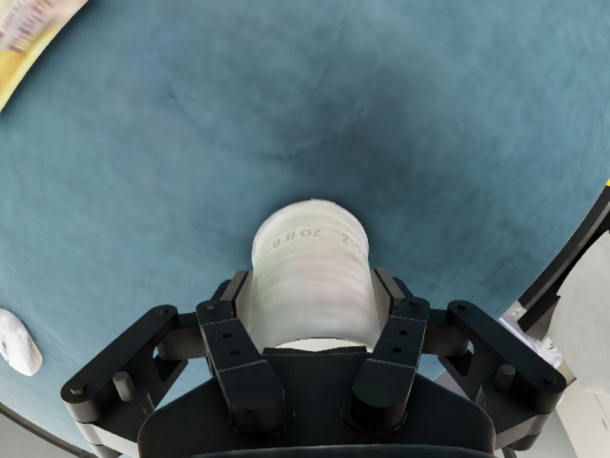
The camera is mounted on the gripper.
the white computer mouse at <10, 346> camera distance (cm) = 20.5
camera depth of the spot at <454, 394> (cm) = 6.2
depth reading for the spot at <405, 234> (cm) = 17.7
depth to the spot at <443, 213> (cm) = 17.0
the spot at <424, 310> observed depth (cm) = 10.2
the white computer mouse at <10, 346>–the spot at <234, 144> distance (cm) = 34.2
